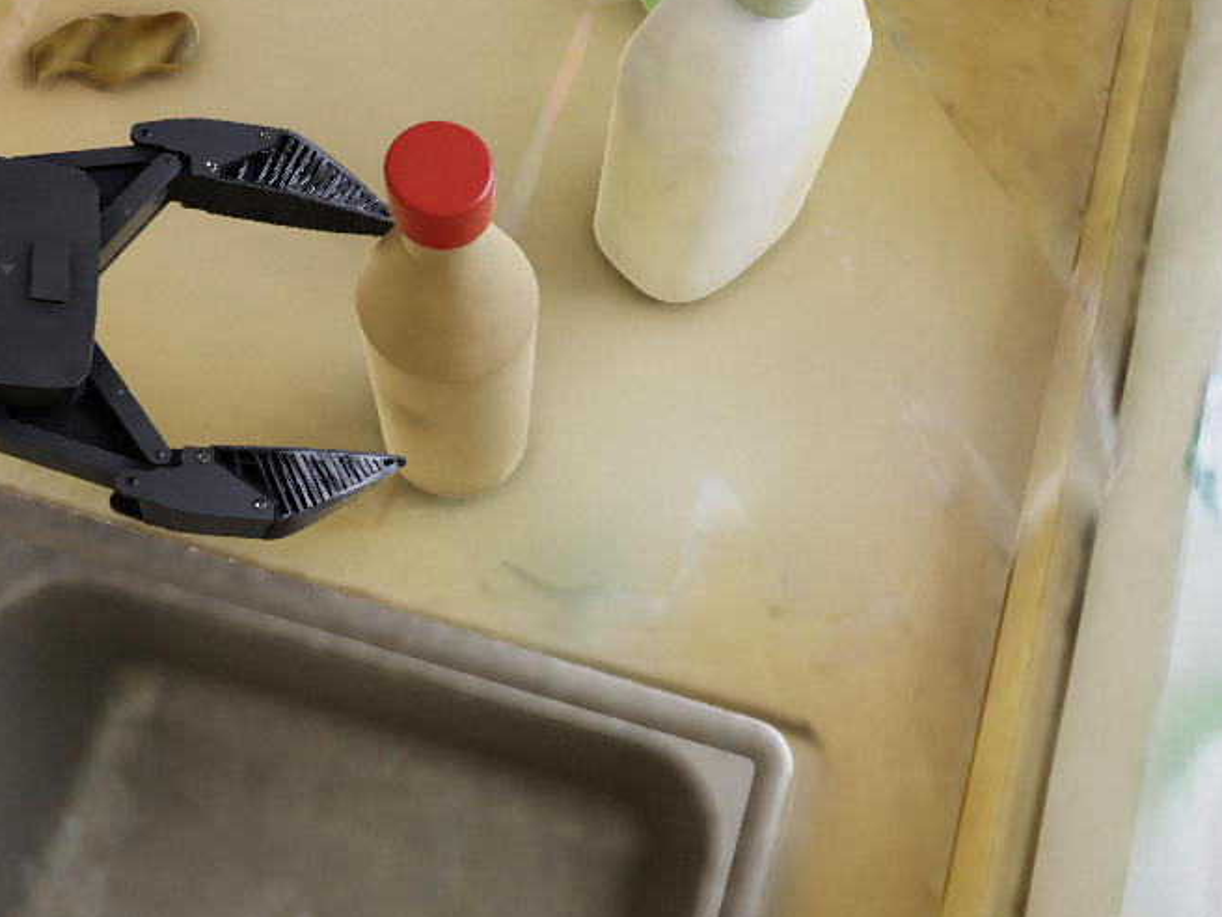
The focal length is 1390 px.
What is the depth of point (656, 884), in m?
0.702
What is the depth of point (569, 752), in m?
0.676
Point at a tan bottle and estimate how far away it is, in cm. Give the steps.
Pixel: (453, 328)
Edge pixels: (359, 328), (538, 288)
Apparent size = sqrt((538 - 359)^2 + (328 - 288)^2) = 183 px
Real size ≈ 6.3 cm
Depth = focal length * real size / apparent size = 1390 * 6.3 / 183 = 47.9 cm
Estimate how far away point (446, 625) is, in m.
0.608
